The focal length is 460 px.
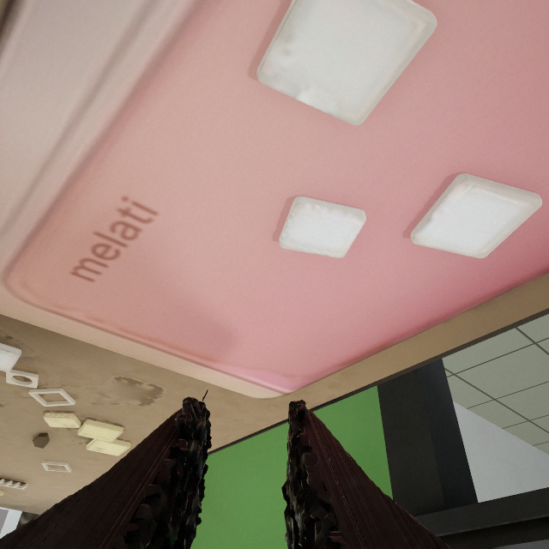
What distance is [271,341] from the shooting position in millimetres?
110

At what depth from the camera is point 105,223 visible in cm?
7.7

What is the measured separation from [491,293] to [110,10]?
0.086 metres

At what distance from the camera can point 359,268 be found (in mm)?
89

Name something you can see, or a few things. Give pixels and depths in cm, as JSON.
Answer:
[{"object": "white square slab", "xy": [485, 225], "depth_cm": 7.7}]

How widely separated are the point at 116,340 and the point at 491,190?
8.5 cm

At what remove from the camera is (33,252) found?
8.3cm

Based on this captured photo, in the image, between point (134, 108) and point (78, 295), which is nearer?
point (134, 108)

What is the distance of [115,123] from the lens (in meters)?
0.062

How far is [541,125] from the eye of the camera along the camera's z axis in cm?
6.4

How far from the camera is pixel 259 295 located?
95 millimetres

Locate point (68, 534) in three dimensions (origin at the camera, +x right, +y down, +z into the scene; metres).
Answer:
(-0.020, 0.026, 0.045)

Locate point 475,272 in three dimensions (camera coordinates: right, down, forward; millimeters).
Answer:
(40, 0, 91)

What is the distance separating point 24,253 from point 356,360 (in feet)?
0.265

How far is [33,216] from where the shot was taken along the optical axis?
0.249 feet

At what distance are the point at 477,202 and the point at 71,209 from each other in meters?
0.066

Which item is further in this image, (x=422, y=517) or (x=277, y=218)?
(x=422, y=517)
